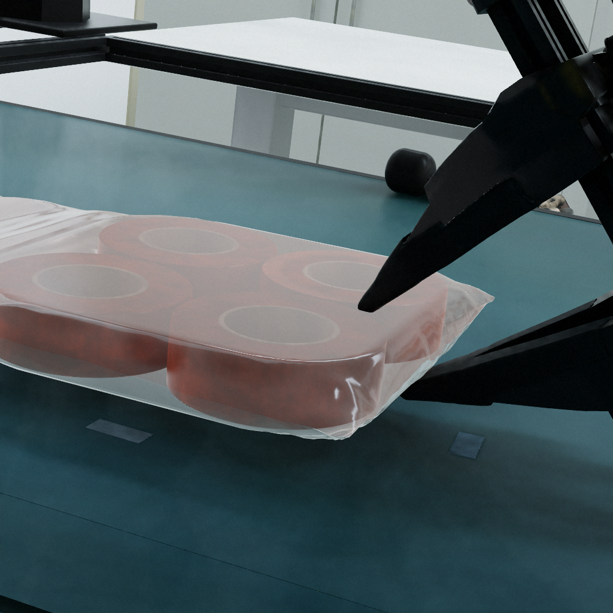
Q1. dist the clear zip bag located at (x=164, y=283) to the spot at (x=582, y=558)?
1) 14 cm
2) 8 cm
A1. 1)

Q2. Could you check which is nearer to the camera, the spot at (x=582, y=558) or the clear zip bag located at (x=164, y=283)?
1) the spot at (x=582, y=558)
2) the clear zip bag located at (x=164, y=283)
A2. 1)

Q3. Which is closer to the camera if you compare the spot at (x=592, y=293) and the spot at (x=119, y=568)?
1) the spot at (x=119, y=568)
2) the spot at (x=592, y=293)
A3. 1)

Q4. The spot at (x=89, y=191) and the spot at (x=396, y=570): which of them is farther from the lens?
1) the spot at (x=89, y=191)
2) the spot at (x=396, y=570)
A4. 1)

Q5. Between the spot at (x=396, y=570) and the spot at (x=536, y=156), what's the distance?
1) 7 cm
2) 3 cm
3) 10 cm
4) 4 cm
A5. 3)

